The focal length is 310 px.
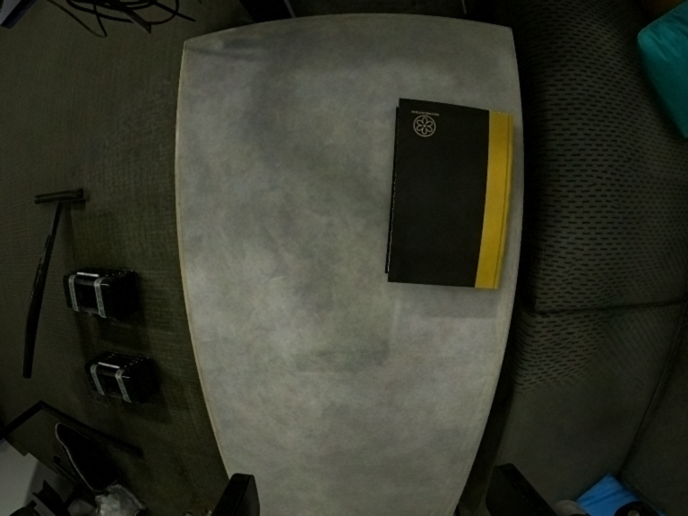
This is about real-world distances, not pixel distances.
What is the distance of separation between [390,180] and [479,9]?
2.743ft

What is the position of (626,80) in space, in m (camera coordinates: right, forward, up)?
(0.540, 0.348, 0.340)

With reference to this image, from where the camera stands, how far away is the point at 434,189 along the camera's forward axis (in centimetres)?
37.8

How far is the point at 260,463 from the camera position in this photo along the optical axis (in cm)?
55.9

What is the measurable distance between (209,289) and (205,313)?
46mm

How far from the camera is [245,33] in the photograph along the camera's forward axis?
1.297 ft

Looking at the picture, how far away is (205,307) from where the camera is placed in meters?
0.491

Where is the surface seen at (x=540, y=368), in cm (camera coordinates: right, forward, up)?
(41.4, 53.7, -23.3)

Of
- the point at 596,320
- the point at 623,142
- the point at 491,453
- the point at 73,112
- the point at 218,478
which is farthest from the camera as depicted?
the point at 218,478

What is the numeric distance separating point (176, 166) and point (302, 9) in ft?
2.379

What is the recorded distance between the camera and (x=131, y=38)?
808 mm

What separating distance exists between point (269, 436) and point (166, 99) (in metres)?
1.057

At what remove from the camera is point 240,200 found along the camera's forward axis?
1.476 feet

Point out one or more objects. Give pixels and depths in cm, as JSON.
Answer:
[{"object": "black rectangular block", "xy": [139, 375], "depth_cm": 94.7}]

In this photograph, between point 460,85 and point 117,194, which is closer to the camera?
point 460,85

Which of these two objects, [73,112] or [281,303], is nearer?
[281,303]

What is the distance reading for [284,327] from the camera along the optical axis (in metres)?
0.485

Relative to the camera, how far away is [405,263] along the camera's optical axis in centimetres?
40.0
